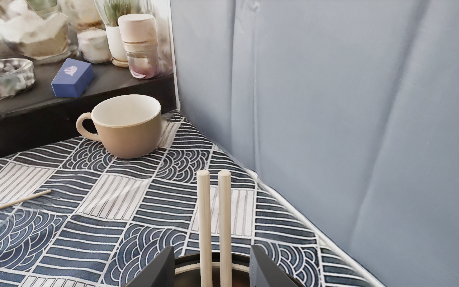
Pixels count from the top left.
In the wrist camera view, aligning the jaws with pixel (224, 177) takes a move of 1 cm right and 3 cm up.
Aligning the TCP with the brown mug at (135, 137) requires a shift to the left.
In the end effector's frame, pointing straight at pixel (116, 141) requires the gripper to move down.
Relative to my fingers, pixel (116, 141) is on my left.
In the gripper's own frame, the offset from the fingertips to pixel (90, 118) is 19 cm left, 3 cm down and 34 cm forward.
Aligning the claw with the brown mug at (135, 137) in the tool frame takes 12 cm left and 5 cm down.
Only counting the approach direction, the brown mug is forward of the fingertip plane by 31 cm.
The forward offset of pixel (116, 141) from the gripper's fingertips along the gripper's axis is 30 cm.
